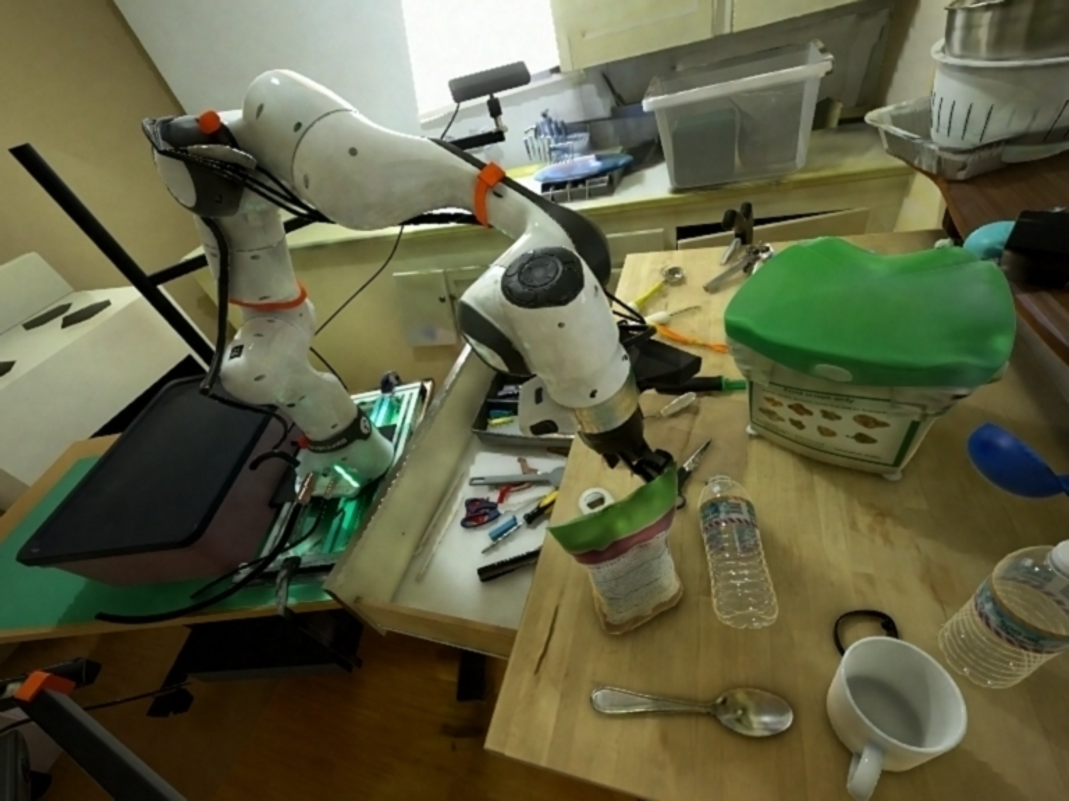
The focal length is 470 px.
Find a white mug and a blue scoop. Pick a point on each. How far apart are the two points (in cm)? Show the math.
White mug: at (888, 686), depth ≈ 44.3 cm
Blue scoop: at (1009, 473), depth ≈ 41.1 cm
Offset in the image plane ≈ 22.2 cm
Depth offset = 44.3 - 41.1 = 3.2 cm
Total distance = sqrt(offset in the image plane^2 + depth offset^2) = sqrt(22.2^2 + 3.2^2) = 22.4 cm
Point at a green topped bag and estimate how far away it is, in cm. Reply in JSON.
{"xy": [628, 558], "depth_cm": 46.7}
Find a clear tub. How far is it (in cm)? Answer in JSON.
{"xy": [764, 96], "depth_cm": 118.4}
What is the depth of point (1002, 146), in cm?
75.3
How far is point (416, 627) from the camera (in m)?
0.769
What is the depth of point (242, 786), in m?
1.335
